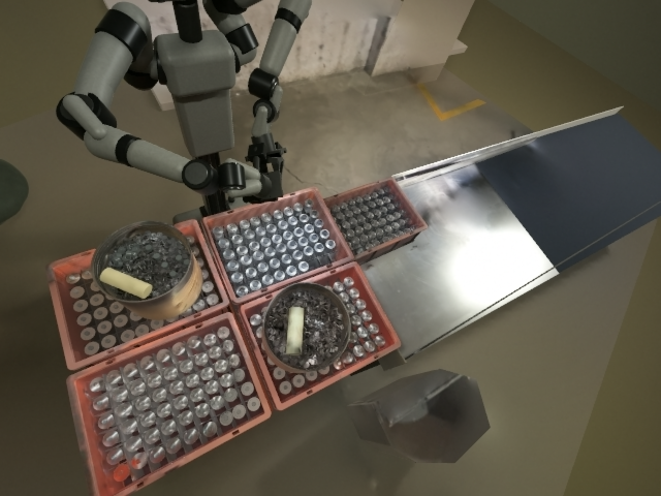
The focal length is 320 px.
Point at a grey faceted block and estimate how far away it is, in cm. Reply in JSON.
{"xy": [443, 404], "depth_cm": 142.1}
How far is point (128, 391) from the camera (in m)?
0.80
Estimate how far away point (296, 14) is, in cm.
76.1
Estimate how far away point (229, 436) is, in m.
0.76
